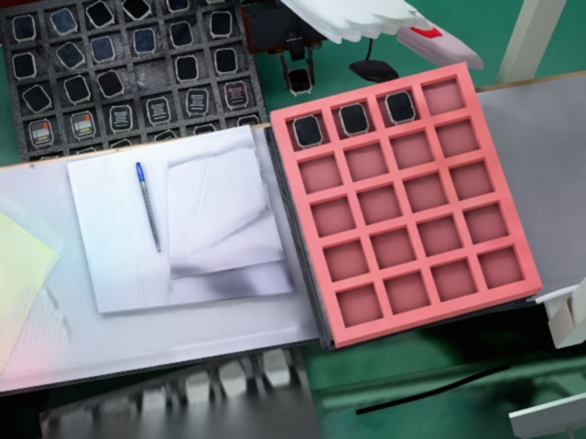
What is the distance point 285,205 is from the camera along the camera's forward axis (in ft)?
6.253

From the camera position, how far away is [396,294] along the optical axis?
5.853 feet

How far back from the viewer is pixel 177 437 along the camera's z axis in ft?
6.690

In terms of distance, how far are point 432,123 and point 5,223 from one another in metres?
0.675

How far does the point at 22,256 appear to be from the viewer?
1.903 meters

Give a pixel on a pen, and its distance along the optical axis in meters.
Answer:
(146, 199), 1.910 meters

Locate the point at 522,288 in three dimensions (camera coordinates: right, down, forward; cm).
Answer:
(32.7, 9.9, 176.9)

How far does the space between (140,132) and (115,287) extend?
0.378 m

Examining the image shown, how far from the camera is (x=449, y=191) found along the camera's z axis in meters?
1.814

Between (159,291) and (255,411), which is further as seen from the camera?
(255,411)

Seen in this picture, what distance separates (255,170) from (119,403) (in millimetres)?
466

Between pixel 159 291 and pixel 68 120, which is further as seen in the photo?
pixel 68 120

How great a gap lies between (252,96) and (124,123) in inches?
8.97

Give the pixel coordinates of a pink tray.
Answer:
(370,250)

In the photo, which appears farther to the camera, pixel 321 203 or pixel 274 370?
pixel 274 370

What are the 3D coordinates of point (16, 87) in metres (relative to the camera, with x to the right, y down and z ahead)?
(-0.488, -0.233, 2.183)

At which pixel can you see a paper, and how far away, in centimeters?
(231, 198), 191.0 centimeters

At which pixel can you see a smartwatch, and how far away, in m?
(296, 75), 2.208 m

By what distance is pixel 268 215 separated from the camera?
1906 mm

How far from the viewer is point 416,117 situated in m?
1.865

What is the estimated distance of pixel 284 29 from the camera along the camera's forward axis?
212.1cm
